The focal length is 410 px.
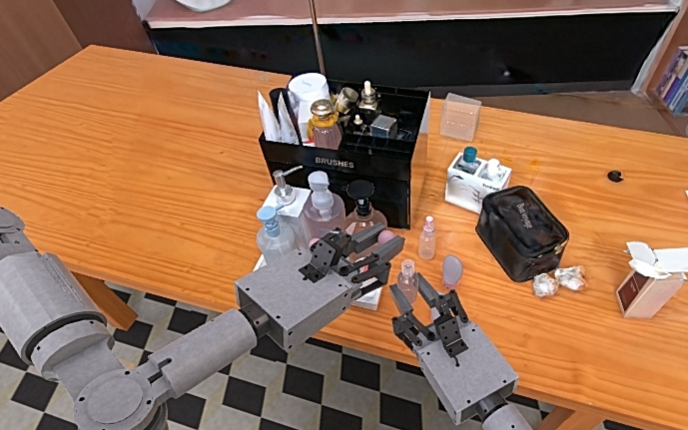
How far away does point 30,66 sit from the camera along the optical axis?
184.3cm

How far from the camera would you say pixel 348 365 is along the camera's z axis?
4.769 feet

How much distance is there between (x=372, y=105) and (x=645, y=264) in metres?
0.575

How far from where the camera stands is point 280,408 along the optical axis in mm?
1387

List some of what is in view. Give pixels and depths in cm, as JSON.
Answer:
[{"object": "translucent plastic box", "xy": [454, 121], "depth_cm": 104.9}, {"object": "black zippered pouch", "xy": [510, 228], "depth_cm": 74.1}, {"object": "brown cardboard box", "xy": [666, 269], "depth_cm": 56.9}]

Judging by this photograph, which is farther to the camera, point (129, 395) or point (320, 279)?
point (320, 279)

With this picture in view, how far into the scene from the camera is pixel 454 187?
0.885m

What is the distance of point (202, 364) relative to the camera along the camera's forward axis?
1.269ft

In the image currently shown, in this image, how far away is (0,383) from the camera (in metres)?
1.605

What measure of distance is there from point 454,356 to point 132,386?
1.108ft

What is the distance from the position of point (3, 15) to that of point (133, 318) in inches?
45.81

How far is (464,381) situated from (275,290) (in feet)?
0.818

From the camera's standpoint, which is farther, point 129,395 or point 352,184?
point 352,184

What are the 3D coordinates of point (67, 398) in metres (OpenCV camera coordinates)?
(-0.928, 0.654, 1.528)

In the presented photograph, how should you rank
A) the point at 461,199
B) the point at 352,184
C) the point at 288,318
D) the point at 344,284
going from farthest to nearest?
the point at 461,199, the point at 352,184, the point at 344,284, the point at 288,318

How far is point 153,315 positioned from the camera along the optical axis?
1.718 m

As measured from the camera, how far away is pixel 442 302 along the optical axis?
1.847 feet

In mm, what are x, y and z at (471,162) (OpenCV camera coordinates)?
(283, -105, 847)
